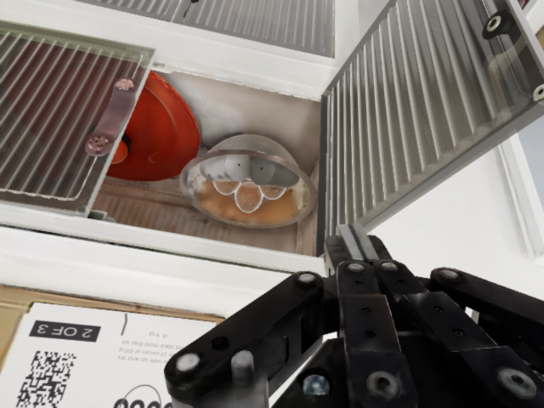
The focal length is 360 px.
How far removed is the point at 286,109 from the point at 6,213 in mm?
331

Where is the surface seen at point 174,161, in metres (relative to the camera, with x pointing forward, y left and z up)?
(0.562, 0.151, 0.066)

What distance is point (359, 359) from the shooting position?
0.077m

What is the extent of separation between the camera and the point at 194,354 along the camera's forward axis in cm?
8.9

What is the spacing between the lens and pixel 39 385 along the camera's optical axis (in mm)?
277

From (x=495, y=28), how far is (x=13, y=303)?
39.7cm

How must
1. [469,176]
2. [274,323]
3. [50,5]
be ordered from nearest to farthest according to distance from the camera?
[274,323] → [50,5] → [469,176]

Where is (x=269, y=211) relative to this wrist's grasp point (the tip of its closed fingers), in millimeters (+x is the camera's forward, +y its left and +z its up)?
(429, 38, 7)

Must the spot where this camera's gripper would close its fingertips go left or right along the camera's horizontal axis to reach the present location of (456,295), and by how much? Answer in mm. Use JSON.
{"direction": "right", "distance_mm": 22}

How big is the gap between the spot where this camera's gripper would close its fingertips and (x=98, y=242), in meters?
0.187

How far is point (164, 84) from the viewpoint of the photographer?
0.433m

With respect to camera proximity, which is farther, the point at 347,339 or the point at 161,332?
the point at 161,332

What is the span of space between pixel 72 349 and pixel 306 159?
1.287ft

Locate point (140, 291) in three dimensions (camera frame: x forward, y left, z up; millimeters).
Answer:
(297, 107, -71)

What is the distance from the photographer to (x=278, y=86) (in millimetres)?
403

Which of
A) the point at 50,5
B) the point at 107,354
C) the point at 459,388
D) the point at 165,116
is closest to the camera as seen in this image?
the point at 459,388

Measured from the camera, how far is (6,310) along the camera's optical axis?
0.304 m

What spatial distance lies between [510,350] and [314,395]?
1.71 inches

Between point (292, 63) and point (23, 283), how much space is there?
1.139ft

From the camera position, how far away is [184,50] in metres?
0.396

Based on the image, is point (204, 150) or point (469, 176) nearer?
point (204, 150)

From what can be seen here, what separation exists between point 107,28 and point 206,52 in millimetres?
109

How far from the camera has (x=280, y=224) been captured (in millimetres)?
590

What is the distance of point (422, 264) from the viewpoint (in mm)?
701

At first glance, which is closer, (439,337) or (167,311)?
(439,337)

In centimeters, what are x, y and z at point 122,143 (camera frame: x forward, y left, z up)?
(53.6, 22.0, 9.0)

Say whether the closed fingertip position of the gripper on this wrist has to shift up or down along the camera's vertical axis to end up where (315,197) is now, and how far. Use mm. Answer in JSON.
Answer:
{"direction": "up", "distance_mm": 28}
